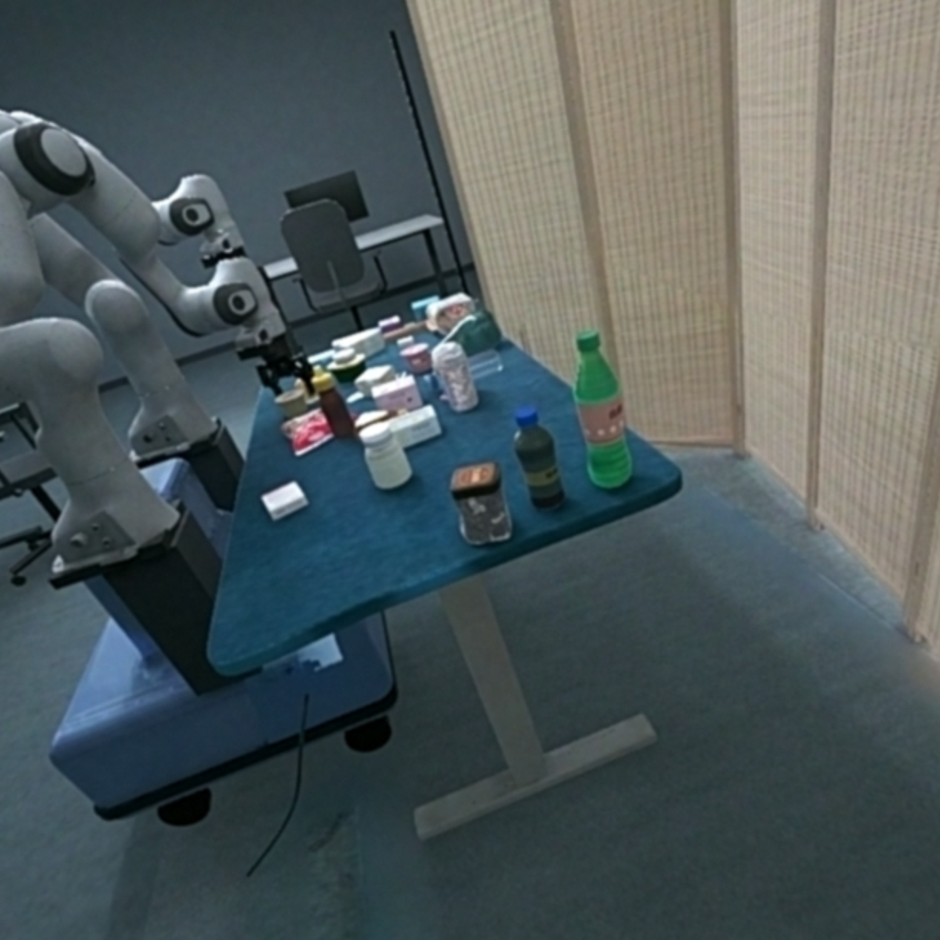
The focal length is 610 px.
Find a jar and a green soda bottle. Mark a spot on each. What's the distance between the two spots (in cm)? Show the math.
Jar: at (473, 518), depth ≈ 82.7 cm
Green soda bottle: at (605, 452), depth ≈ 85.2 cm
Gap across the image ≈ 20.6 cm
Depth gap = 85.2 - 82.7 = 2.5 cm
Total distance = √(gap across the image² + depth gap²) = √(20.6² + 2.5²) = 20.8 cm
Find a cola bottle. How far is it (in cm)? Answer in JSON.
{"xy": [544, 460], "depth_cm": 83.3}
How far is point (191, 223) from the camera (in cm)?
153.1
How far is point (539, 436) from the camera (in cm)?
82.2
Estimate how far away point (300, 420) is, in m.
1.403
